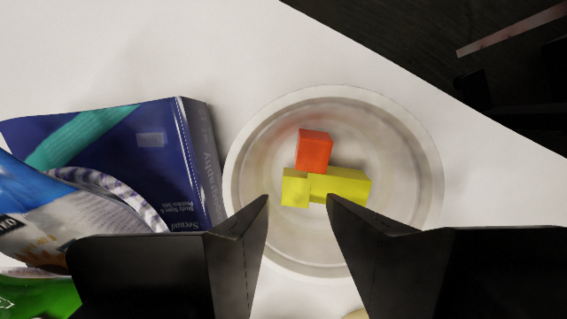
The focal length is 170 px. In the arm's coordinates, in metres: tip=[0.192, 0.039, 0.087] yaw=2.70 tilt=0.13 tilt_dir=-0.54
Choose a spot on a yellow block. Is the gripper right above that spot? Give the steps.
Yellow block: pixel (291, 190)
Spot straight below the gripper: (299, 178)
Offset right in the image ≈ -0.007 m
Offset up in the image ≈ -0.011 m
Image right, in the arm's axes = (cos(yaw), sin(yaw)) = (cos(2.70), sin(2.70)) = (-0.904, 0.427)
Image up, in the arm's axes = (-sin(yaw), cos(yaw)) = (-0.427, -0.904)
Move = offset right · image right + offset up · image up = -0.007 · (-0.904, 0.427) + (-0.011) · (-0.427, -0.904) = (0.011, 0.007) m
Target = tip + move = (0.192, 0.039) + (0.011, 0.007) = (0.203, 0.046) m
Distance to move = √(0.011² + 0.007²) = 0.013 m
Lined up (within 0.02 m)? 0.013 < 0.02, so yes
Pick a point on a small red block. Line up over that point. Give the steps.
Small red block: pixel (312, 159)
Spot straight below the gripper: (299, 178)
Offset right in the image ≈ 0.010 m
Offset up in the image ≈ 0.018 m
Image right, in the arm's axes = (cos(yaw), sin(yaw)) = (cos(2.70), sin(2.70)) = (-0.904, 0.427)
Image up, in the arm's axes = (-sin(yaw), cos(yaw)) = (-0.427, -0.904)
Move = offset right · image right + offset up · image up = 0.010 · (-0.904, 0.427) + 0.018 · (-0.427, -0.904) = (-0.017, -0.012) m
Target = tip + move = (0.192, 0.039) + (-0.017, -0.012) = (0.175, 0.027) m
Distance to move = √((-0.017)² + (-0.012)²) = 0.021 m
Lined up to begin with (within 0.02 m)? 0.021 ≥ 0.02, so no
